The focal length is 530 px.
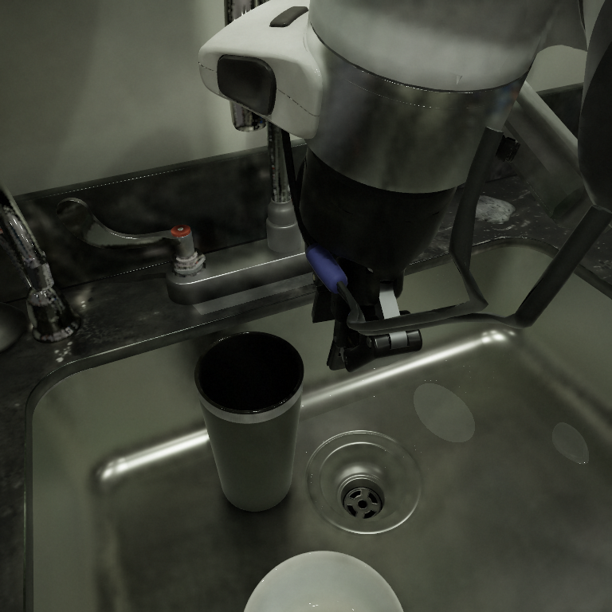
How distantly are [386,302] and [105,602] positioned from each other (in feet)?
1.156

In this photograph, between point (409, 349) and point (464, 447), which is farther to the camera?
point (464, 447)

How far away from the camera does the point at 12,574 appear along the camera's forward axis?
0.314m

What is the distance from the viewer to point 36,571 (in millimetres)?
342

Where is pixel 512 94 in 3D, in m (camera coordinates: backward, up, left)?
(-0.193, 0.078, -0.076)

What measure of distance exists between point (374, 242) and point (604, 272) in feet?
1.247

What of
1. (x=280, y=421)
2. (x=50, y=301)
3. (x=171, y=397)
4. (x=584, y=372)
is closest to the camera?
(x=280, y=421)

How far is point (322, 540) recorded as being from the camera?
0.475 meters

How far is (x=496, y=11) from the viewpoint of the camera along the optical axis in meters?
0.161

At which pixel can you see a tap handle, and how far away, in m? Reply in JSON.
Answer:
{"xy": [89, 226], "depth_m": 0.469}

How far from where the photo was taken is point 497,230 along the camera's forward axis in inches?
23.26

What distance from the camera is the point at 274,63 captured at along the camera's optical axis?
8.15 inches

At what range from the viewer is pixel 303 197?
26.5cm

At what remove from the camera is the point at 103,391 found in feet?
1.602

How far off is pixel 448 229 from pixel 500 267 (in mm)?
77

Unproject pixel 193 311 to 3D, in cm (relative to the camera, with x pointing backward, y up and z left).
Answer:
(-50.2, -0.5, 10.8)

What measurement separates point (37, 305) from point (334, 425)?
316 millimetres

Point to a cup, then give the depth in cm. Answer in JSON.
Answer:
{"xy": [237, 366], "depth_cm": 46.5}

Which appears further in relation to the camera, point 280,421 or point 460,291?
point 460,291
